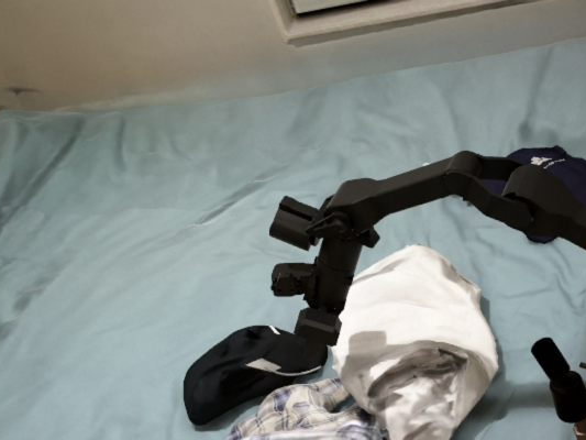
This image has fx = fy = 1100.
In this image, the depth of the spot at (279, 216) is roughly 5.1 ft.
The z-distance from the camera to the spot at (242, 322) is 6.6 ft.
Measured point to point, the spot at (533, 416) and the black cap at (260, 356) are 1.5 ft apart.
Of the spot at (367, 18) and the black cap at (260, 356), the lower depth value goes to the black cap at (260, 356).
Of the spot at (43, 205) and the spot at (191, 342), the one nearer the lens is the spot at (191, 342).
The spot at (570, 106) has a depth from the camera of 7.2 ft.
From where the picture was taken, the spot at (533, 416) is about 5.1 ft away.
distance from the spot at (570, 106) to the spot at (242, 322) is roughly 2.6 ft
